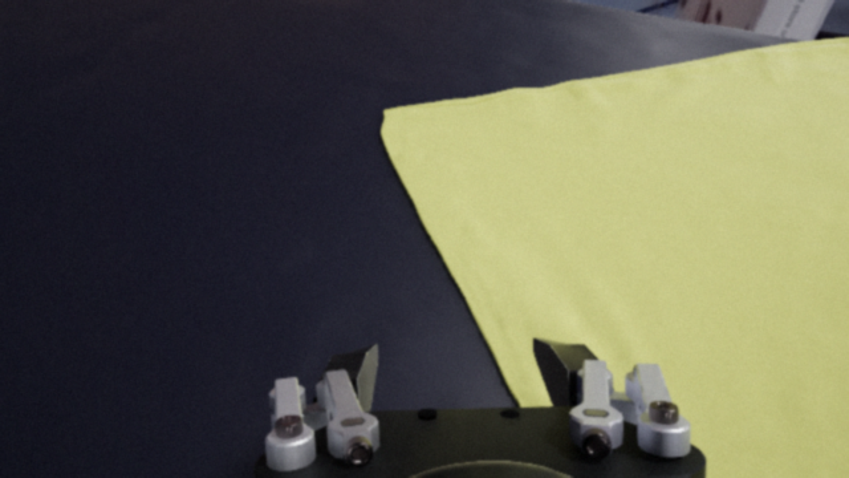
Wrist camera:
- What depth does the camera see point (793, 348) at?
- 29.3 cm
- in gripper frame, up/down to point (295, 19)?
- up: 21.8 cm
- In 3D, how far are the fingertips from point (147, 383)?
- 15.3 cm
- Distance from the jaw tips to point (295, 19) along the approach axis?
- 32.7 cm
- Left of the end effector or right of it, where's point (793, 348)?
- right
- Where does point (793, 348) lie vertically with respect to the gripper's line of approach, according to the wrist camera?
- down: 1.9 cm
